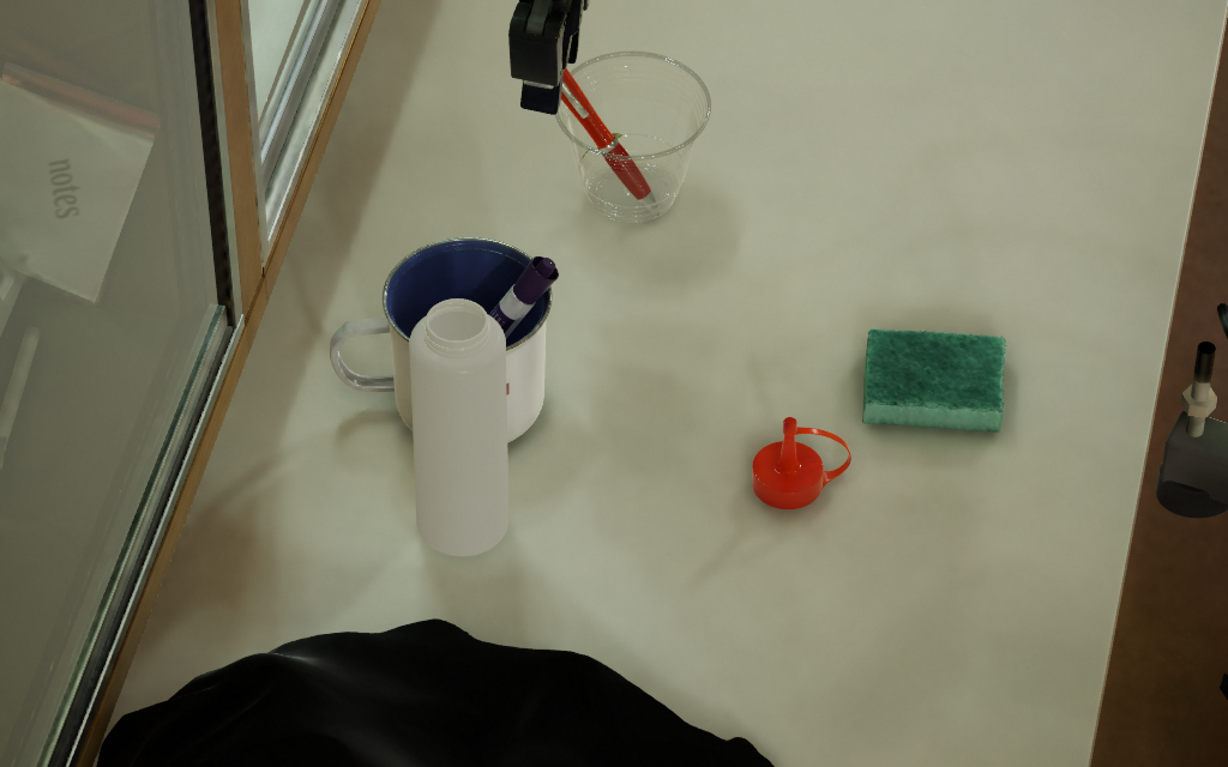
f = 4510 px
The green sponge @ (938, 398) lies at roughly 262 centimetres from the camera.
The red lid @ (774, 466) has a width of 6 centimetres.
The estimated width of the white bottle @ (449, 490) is 5 centimetres.
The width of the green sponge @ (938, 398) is 8 centimetres.
